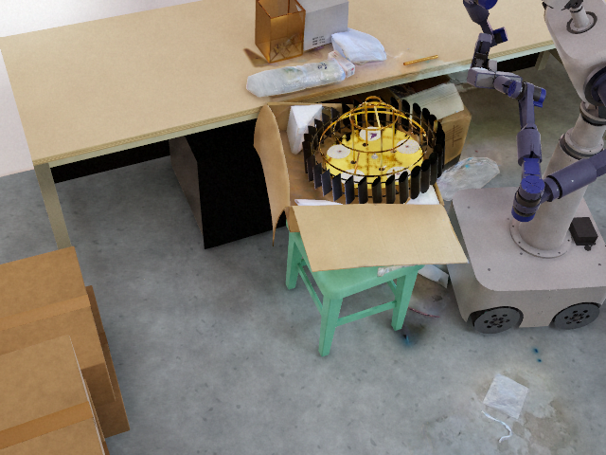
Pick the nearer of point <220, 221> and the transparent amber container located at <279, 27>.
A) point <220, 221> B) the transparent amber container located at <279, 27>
B
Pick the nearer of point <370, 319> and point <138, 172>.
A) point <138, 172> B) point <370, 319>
B
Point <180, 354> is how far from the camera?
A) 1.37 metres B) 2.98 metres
B
